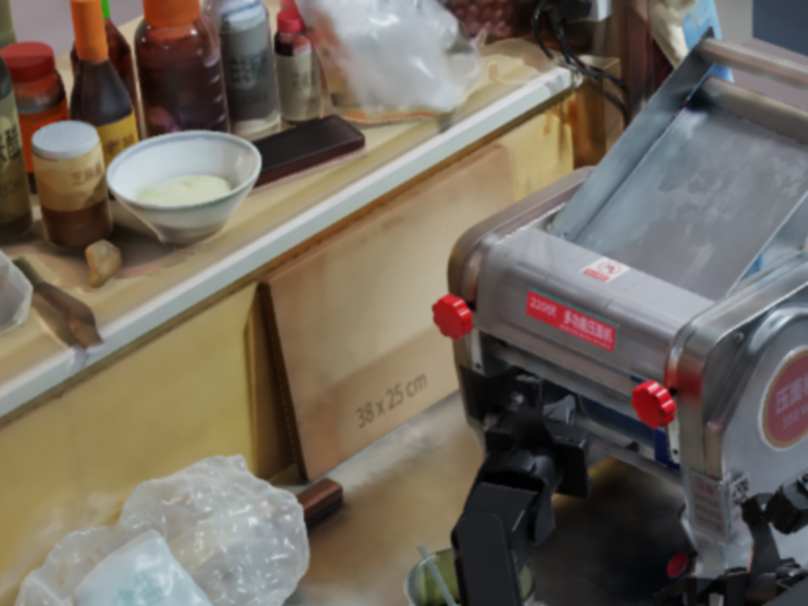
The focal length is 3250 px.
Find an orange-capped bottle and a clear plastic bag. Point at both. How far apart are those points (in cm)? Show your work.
Orange-capped bottle: at (199, 91), depth ~ 353.1 cm
Clear plastic bag: at (234, 547), depth ~ 336.9 cm
Offset across the image ~ 49.1 cm
Depth offset = 353.1 - 336.9 = 16.2 cm
Straight-line distance = sqrt(offset across the image**2 + depth offset**2) = sqrt(49.1**2 + 16.2**2) = 51.7 cm
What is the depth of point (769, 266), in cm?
322.2
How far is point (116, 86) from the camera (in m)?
3.501
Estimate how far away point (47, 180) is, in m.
3.428
